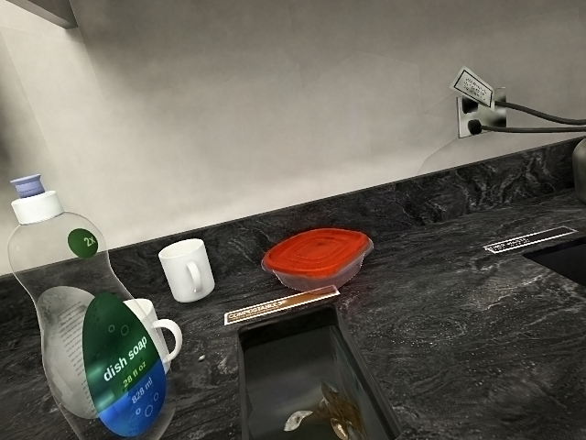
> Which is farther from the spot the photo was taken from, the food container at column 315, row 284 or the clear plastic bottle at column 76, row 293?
The food container.
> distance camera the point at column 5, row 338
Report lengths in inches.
25.0 inches.
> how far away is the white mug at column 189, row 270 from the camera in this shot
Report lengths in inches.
23.8 inches.
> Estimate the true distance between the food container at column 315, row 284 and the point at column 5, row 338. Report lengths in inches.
21.7 inches.
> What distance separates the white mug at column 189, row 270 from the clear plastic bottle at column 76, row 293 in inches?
12.3 inches.
